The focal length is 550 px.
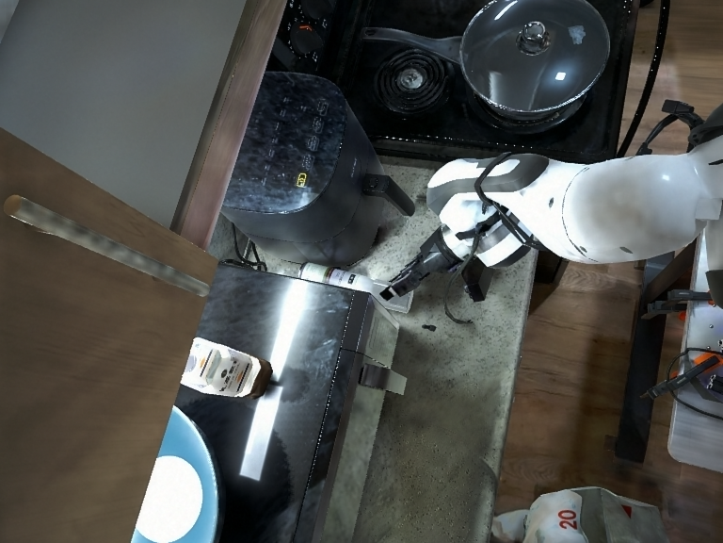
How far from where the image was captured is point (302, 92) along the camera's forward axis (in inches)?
36.38

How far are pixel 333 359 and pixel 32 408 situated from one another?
483 millimetres

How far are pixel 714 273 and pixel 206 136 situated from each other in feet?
1.583

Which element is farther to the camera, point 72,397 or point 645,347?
point 645,347

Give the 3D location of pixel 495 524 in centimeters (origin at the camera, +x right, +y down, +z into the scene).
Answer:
(42.0, 79.0, 172.2)

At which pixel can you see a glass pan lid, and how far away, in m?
(494, 64), 1.024 m

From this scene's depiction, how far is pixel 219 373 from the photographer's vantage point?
66.7 cm

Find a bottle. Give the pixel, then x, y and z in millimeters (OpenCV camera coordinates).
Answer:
(223,367), at (-168, 116, 670)

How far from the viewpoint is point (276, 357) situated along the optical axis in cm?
82.7

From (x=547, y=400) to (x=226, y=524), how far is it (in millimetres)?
1282

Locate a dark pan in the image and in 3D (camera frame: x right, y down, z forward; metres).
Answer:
(422,43), at (0.119, -0.446, 1.081)

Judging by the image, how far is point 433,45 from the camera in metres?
1.083

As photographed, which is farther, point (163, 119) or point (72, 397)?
point (163, 119)

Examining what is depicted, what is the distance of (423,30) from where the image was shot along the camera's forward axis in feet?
3.905

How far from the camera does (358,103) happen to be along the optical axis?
117.8 cm

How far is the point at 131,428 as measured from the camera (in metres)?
0.458

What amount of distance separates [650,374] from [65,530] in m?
1.668

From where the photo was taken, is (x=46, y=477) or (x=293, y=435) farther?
(x=293, y=435)

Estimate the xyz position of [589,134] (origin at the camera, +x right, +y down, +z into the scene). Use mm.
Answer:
(434, -260, 1047)

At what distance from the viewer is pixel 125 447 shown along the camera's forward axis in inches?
17.93
